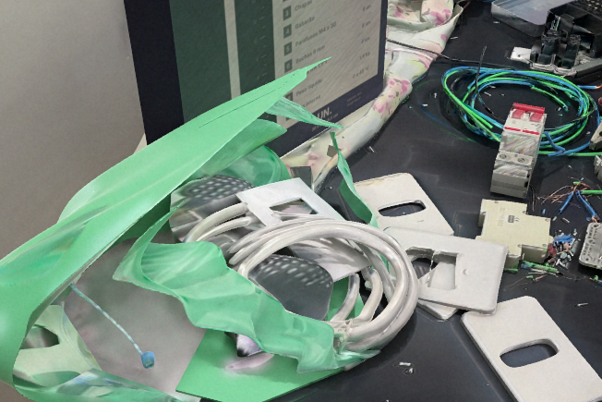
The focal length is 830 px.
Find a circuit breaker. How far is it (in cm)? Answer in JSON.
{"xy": [516, 126], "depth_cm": 82.2}
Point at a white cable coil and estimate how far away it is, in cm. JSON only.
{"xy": [349, 230], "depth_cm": 70.5}
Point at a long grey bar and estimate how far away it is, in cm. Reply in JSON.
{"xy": [595, 64], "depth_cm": 102.2}
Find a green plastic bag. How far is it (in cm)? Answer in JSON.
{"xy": [225, 136], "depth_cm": 61.3}
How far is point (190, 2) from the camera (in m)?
0.70
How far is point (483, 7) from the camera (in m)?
1.18
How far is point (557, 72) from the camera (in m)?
1.03
